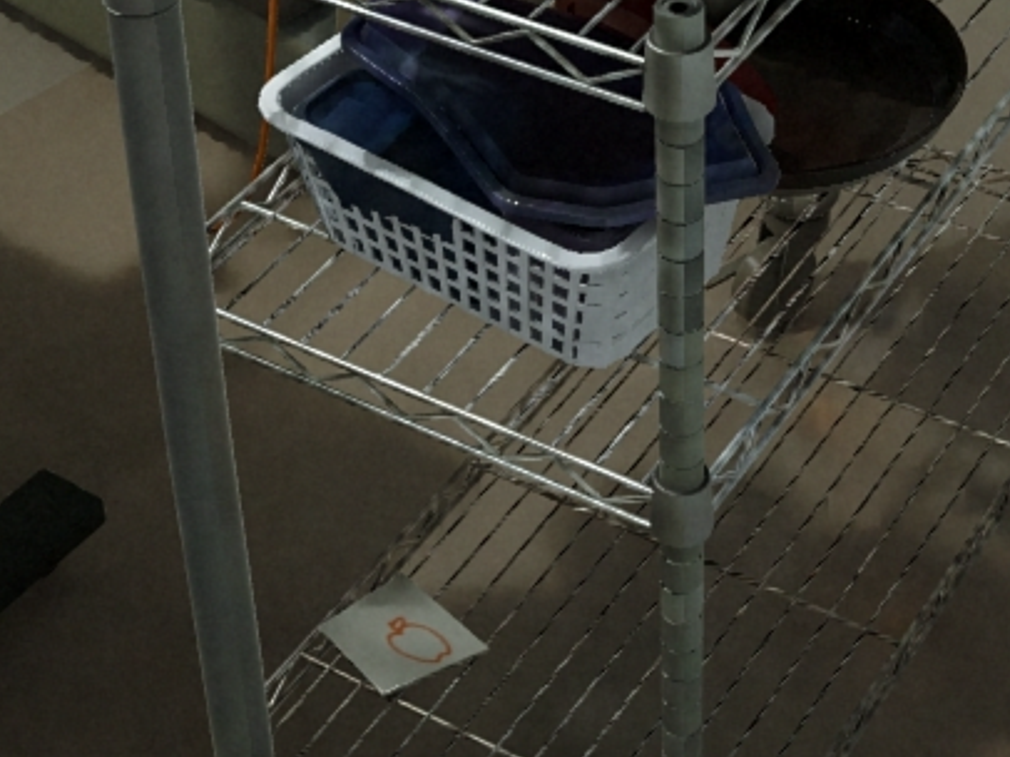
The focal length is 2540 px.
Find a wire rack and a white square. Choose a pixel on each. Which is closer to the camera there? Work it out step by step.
Wire rack: at (692, 85), depth ≈ 126.7 cm
White square: at (411, 623), depth ≈ 195.3 cm
Comparison: 126.7 < 195.3
Closer: wire rack
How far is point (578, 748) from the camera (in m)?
2.172
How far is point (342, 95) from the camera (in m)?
1.593
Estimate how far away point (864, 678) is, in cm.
222.7
